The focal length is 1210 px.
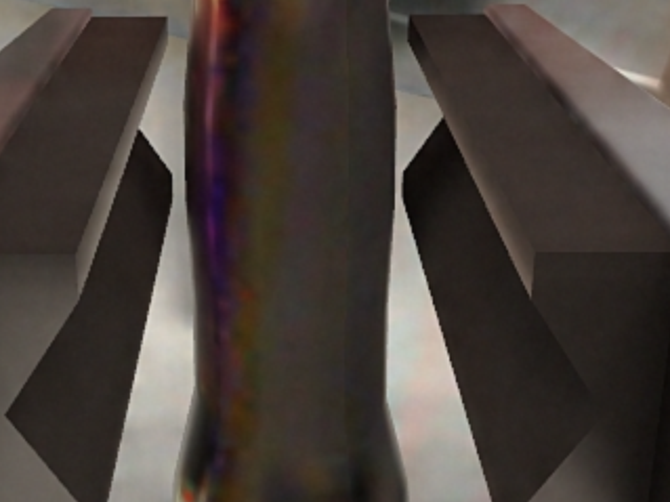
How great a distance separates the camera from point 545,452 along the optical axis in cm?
7.1

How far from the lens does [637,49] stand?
148 mm

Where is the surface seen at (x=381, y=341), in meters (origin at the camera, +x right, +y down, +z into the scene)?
(0.004, 0.009, 0.117)

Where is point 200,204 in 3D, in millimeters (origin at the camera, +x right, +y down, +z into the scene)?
(-13, -4, 113)

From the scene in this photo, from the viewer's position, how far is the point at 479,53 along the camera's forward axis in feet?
0.342

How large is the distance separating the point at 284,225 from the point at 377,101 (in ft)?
0.046

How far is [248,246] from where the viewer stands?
11.1 cm

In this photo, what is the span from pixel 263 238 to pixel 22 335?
0.158 ft

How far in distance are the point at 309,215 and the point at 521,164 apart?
3.7cm

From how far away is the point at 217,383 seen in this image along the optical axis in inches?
4.56

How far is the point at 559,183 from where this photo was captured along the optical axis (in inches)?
2.88

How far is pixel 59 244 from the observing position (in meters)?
0.063

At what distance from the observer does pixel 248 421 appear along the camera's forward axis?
0.116m

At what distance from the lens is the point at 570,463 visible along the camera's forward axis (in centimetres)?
6.8

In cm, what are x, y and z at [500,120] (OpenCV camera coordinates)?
(1.2, -0.9, 8.5)

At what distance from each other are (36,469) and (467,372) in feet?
0.105
